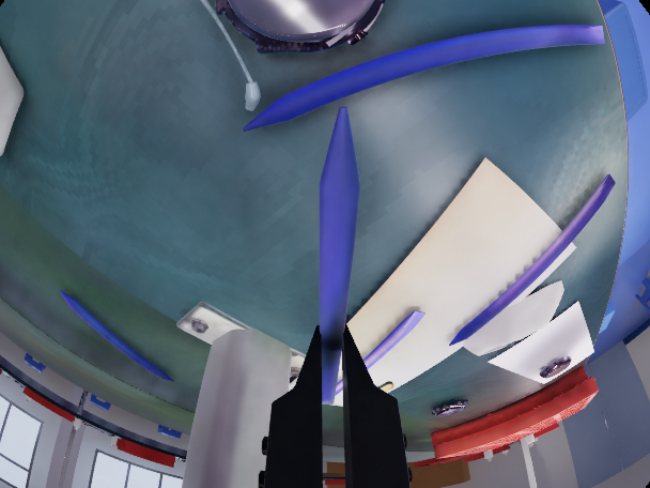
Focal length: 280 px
(1) Could you check which is nearer to the camera, the white paper at (569, 342) or the blue stick at (567, 235)?
Solution: The blue stick.
(2) Who's closer to the camera, the point at (113, 159) or the red tray at (513, 427)?
Solution: The point at (113, 159).
(3) distance camera the point at (31, 238)
Roughly is fine.
Solution: 5in.
(4) What distance is the point at (126, 334) from the camera at? Roughly is fine.
Solution: 7in.
(5) quick check: the point at (138, 120) or the point at (151, 267) closer to cam?
Solution: The point at (138, 120).
(6) Determine the distance from the red tray at (513, 427) to the blue stick at (567, 235). Roughly is fine.
Solution: 18in.
(7) What's the straight distance from the point at (31, 238) over to the white paper at (569, 342)? Roughly is fine.
Solution: 20in.
(8) Straight-line distance, the point at (113, 159) to the point at (272, 286)? Roughly is fine.
Solution: 4in.
